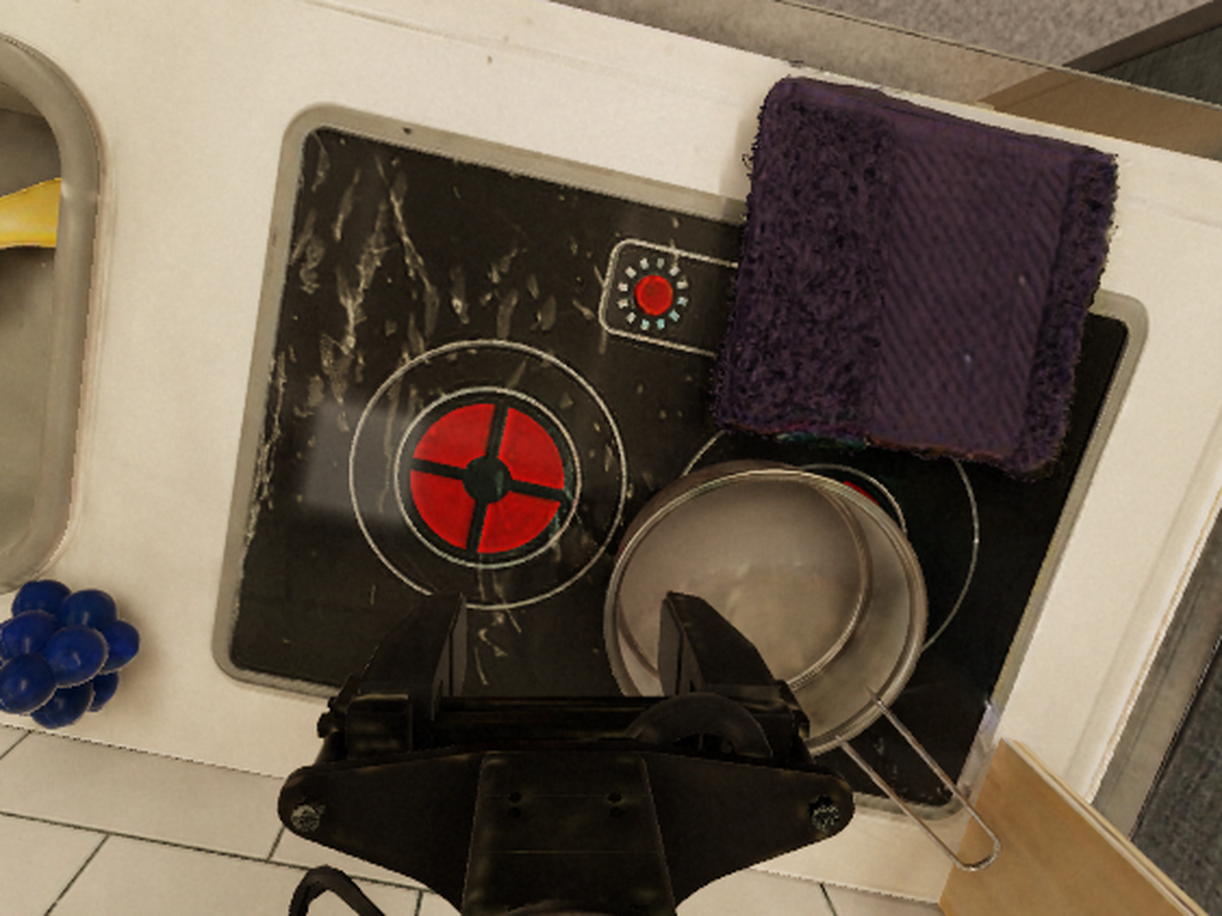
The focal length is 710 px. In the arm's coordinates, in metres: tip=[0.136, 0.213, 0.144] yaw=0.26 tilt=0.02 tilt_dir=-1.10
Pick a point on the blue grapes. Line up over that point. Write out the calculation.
Blue grapes: at (68, 656)
Going straight down, the gripper lands at: (556, 562)
Gap right in the picture ≈ -0.154 m
Gap up in the picture ≈ -0.021 m
Picture right, in the arm's axes = (cos(yaw), sin(yaw)) = (cos(0.26), sin(0.26)) = (0.966, 0.257)
Picture up, in the arm's axes = (-sin(yaw), cos(yaw)) = (-0.257, 0.966)
Move = gap right × picture right + gap up × picture up = -0.154 × (0.966, 0.257) + (-0.021) × (-0.257, 0.966) = (-0.143, -0.060) m
Goal = tip + move = (0.136, 0.213) + (-0.143, -0.060) = (-0.007, 0.153) m
Distance to move = √((-0.143)² + (-0.060)²) = 0.155 m
Lined up already (within 0.02 m)? 0.155 ≥ 0.02, so no
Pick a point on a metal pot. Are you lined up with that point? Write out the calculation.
Metal pot: at (786, 528)
Going straight down, the gripper lands at: (556, 562)
Gap right in the picture ≈ 0.077 m
Gap up in the picture ≈ 0.013 m
Picture right, in the arm's axes = (cos(yaw), sin(yaw)) = (cos(0.26), sin(0.26)) = (0.966, 0.257)
Picture up, in the arm's axes = (-sin(yaw), cos(yaw)) = (-0.257, 0.966)
Move = gap right × picture right + gap up × picture up = 0.077 × (0.966, 0.257) + 0.013 × (-0.257, 0.966) = (0.071, 0.032) m
Goal = tip + move = (0.136, 0.213) + (0.071, 0.032) = (0.207, 0.245) m
Distance to move = √(0.071² + 0.032²) = 0.078 m
Lined up (within 0.02 m)? 0.078 ≥ 0.02, so no
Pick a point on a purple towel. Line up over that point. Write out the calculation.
Purple towel: at (899, 255)
Going straight down, the gripper lands at: (556, 562)
Gap right in the picture ≈ 0.100 m
Gap up in the picture ≈ 0.102 m
Picture right, in the arm's axes = (cos(yaw), sin(yaw)) = (cos(0.26), sin(0.26)) = (0.966, 0.257)
Picture up, in the arm's axes = (-sin(yaw), cos(yaw)) = (-0.257, 0.966)
Move = gap right × picture right + gap up × picture up = 0.100 × (0.966, 0.257) + 0.102 × (-0.257, 0.966) = (0.070, 0.124) m
Goal = tip + move = (0.136, 0.213) + (0.070, 0.124) = (0.206, 0.337) m
Distance to move = √(0.070² + 0.124²) = 0.142 m
Lined up already (within 0.02 m)? 0.142 ≥ 0.02, so no
